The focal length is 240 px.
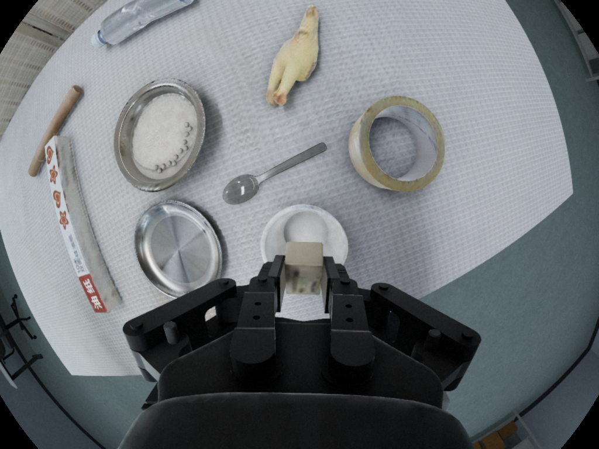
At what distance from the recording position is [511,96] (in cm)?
23.1

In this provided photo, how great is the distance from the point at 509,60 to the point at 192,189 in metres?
0.544

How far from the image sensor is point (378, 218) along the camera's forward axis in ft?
0.913

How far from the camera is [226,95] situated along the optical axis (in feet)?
0.827

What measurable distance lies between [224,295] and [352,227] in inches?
8.18

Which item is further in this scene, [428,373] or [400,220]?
[400,220]

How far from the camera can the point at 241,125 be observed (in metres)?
0.260

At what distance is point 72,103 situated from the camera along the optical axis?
0.236 metres

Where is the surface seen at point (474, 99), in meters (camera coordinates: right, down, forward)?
(0.249, -0.177, 0.239)

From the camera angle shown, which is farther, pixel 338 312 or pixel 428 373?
pixel 338 312

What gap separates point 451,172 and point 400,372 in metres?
0.291

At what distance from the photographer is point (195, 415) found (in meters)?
0.021

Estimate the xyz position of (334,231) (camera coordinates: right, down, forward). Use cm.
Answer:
(3.5, 0.7, 23.5)

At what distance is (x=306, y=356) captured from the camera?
0.208ft

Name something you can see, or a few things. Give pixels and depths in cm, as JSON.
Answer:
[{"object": "small beige block", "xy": [298, 277], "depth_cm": 15.2}, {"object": "metal bowl", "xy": [125, 116], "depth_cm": 22.1}, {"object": "steel plate", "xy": [174, 234], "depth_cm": 28.8}, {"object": "grey spoon", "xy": [241, 186], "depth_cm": 27.3}, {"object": "yellow tape roll", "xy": [422, 124], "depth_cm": 21.9}]

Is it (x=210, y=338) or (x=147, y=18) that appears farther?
(x=147, y=18)

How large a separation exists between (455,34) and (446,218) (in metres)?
0.284

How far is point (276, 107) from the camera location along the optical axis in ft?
0.835
